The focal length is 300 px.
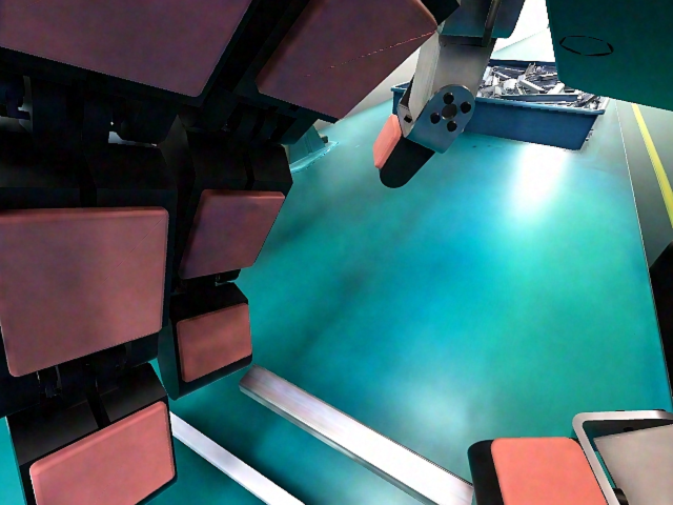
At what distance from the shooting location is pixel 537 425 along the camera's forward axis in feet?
0.41

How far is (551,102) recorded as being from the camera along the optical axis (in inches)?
13.73

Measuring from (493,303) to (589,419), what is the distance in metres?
0.10

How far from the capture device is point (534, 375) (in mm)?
142

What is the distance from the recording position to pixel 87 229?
0.05m

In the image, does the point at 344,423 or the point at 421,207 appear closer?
the point at 344,423

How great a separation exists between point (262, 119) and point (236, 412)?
0.395ft

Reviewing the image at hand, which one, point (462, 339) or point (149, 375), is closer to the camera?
point (149, 375)

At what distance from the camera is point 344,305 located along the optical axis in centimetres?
17.9

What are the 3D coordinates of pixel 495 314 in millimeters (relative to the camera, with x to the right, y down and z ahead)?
(90, 35, 171)

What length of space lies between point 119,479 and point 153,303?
4.0 centimetres

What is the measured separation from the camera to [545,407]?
0.426ft

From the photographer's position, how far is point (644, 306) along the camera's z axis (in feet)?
0.56

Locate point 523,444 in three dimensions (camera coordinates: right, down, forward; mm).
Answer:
(48, 49, 78)

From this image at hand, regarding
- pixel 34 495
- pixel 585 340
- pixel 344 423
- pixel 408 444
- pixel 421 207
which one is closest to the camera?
pixel 34 495

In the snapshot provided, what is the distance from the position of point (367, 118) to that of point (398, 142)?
398 mm

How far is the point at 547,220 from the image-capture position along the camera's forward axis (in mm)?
244

